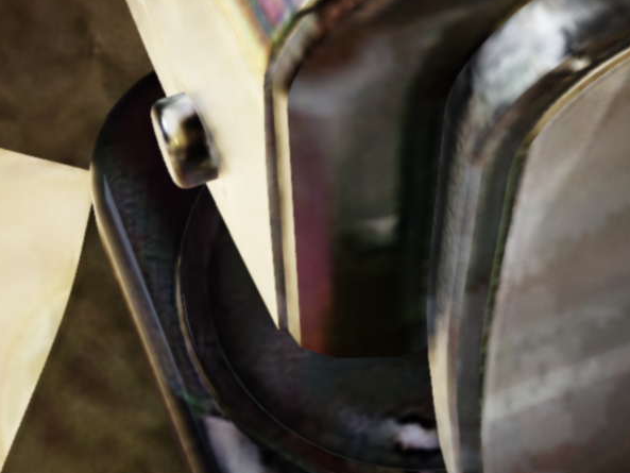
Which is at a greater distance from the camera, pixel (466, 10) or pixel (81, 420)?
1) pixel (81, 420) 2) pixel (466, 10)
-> 1
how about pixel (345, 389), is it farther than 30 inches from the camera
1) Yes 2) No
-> 2
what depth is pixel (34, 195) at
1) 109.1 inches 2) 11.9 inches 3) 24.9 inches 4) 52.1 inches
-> 3
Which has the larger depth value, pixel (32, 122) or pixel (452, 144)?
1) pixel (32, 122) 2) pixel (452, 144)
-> 1
